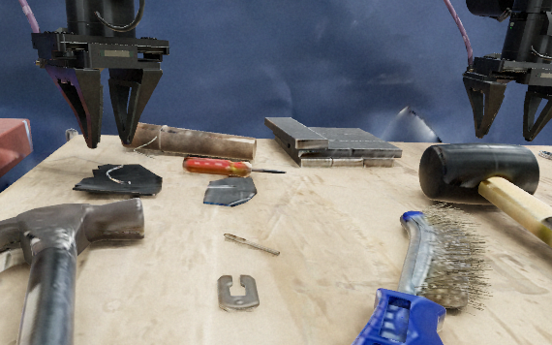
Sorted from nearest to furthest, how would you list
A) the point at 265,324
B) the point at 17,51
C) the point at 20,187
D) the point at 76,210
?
the point at 265,324 → the point at 76,210 → the point at 20,187 → the point at 17,51

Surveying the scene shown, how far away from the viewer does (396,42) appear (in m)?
0.695

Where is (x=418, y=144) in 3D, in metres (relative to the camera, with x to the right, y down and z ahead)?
(0.234, -0.045, 0.683)

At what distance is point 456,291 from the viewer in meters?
0.243

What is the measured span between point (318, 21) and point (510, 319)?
1.753ft

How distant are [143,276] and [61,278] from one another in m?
0.057

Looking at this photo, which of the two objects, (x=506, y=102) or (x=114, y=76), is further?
(x=506, y=102)

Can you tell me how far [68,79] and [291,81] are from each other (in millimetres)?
392

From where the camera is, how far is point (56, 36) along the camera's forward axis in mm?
323

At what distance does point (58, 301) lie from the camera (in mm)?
194

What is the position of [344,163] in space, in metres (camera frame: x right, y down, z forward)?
(0.085, -0.011, 0.521)

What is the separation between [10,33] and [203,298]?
1.855ft

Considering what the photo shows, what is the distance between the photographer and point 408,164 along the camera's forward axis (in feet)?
1.843

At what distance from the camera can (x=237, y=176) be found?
1.520 feet

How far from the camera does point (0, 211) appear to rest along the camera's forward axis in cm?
33.7

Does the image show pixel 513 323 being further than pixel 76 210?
No

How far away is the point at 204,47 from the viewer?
2.120ft
